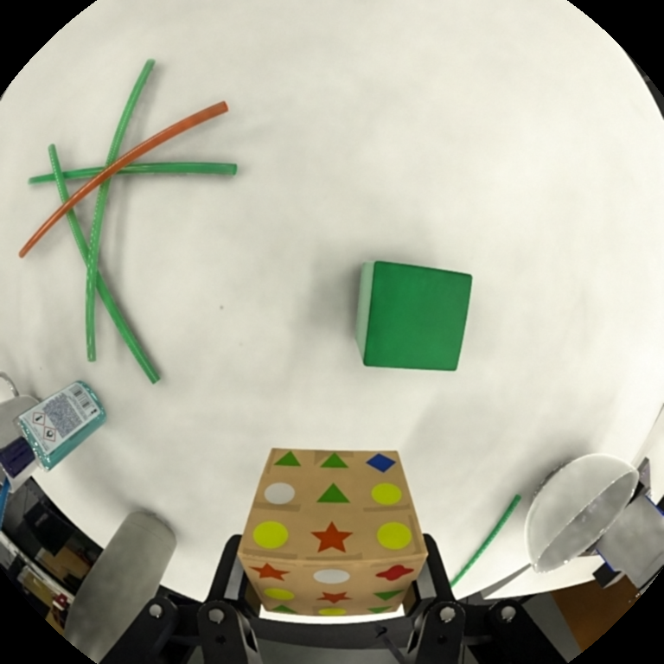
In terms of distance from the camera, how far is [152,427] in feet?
0.644

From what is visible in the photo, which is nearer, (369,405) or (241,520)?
(369,405)

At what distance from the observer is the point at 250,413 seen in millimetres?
192

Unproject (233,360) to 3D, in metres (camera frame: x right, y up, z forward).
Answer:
(-0.067, -0.020, 0.182)

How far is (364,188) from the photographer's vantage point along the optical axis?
0.157 m

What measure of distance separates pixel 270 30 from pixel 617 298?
0.390 meters

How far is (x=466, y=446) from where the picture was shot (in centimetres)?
20.3

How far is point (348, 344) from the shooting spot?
18.0 centimetres

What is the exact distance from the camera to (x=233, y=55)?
0.127 metres

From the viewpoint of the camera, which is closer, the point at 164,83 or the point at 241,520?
the point at 164,83

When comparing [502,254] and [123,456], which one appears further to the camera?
[123,456]

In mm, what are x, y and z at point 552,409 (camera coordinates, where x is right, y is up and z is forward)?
(206, -72, 198)

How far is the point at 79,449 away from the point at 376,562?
0.343m

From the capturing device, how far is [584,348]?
18.4 centimetres

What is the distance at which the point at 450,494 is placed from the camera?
0.216m

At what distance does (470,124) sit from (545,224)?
3.67 inches

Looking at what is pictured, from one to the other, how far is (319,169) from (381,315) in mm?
101
